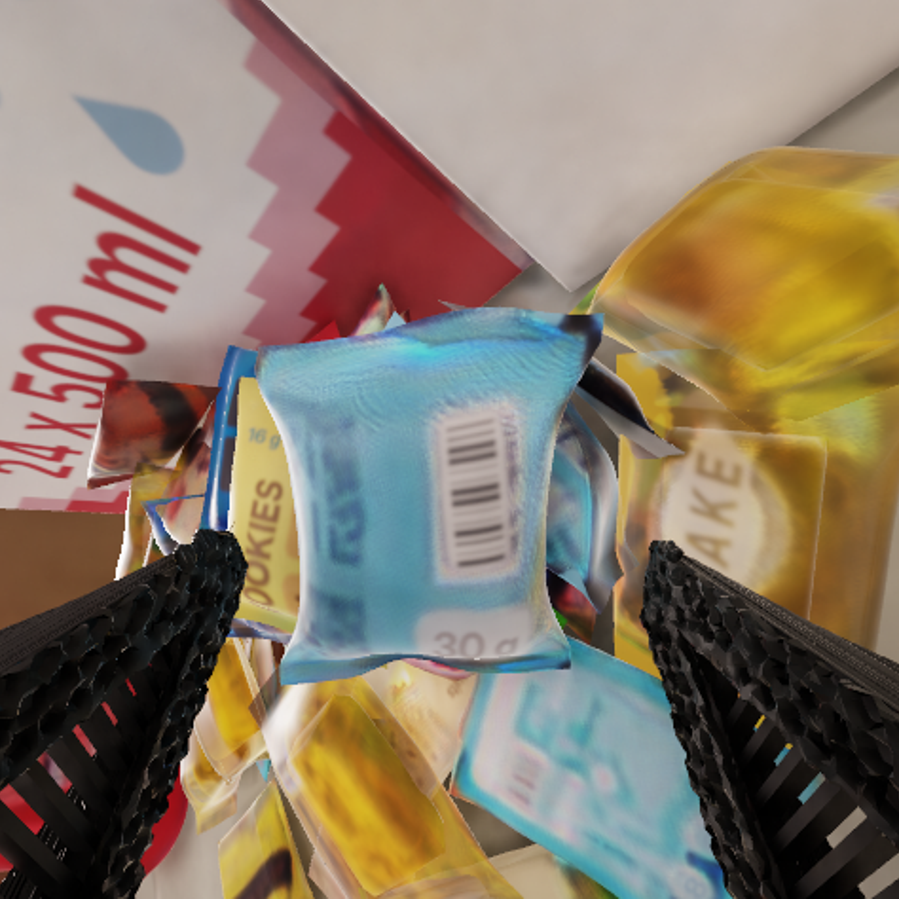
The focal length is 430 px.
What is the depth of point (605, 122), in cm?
12.9
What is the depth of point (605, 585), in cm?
12.1
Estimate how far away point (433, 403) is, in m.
0.097
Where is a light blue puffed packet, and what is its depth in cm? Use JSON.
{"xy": [465, 503], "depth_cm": 9.4}
